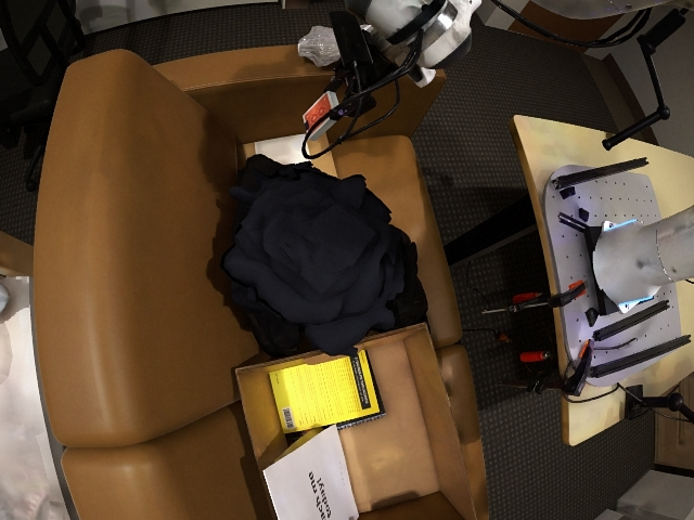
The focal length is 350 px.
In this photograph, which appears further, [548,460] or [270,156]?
[548,460]

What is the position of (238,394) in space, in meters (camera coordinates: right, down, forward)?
(-0.183, 0.226, 0.532)

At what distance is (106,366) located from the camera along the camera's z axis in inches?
12.36

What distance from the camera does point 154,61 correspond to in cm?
133.8

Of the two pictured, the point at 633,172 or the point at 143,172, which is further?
the point at 633,172

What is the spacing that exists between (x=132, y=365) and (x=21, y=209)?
1459mm

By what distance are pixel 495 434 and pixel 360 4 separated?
148.9 cm

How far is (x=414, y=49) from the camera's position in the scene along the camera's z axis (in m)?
0.344

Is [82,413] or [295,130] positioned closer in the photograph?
[82,413]

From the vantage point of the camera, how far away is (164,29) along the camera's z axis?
1393mm

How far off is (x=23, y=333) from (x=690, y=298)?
1.593m

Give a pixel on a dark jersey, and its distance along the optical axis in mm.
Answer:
[335, 270], 433 mm

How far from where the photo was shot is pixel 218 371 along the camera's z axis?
487mm

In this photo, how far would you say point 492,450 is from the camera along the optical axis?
1209mm

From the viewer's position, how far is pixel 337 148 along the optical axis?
879 mm

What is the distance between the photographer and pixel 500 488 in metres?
1.174

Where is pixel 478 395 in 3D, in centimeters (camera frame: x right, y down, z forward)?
(52.9, 54.7, 125.3)

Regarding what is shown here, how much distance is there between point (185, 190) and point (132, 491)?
0.438 m
